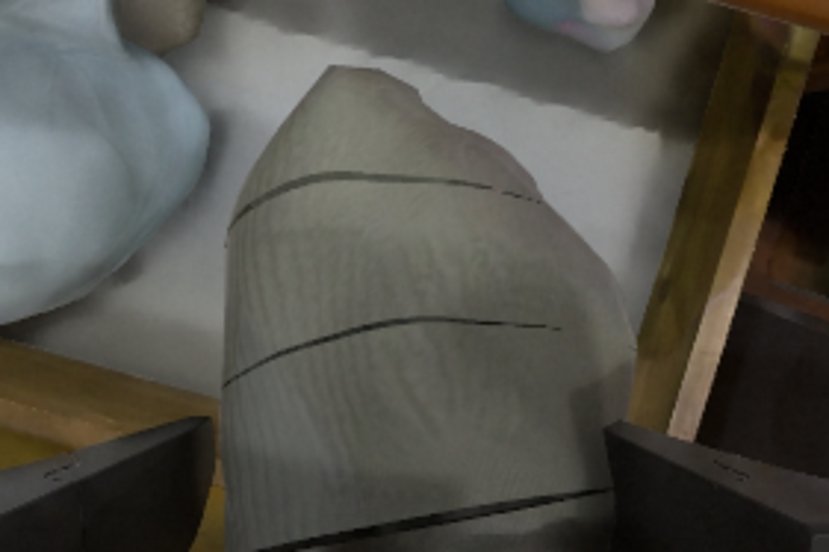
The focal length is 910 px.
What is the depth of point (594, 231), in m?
0.392
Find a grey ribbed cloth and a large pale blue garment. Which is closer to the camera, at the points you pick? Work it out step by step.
Grey ribbed cloth: at (420, 420), depth ≈ 12.3 cm
Large pale blue garment: at (42, 193), depth ≈ 31.7 cm
Depths: 12.3 < 31.7
Closer to the camera: grey ribbed cloth
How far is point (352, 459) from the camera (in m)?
0.127
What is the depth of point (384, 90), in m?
0.158
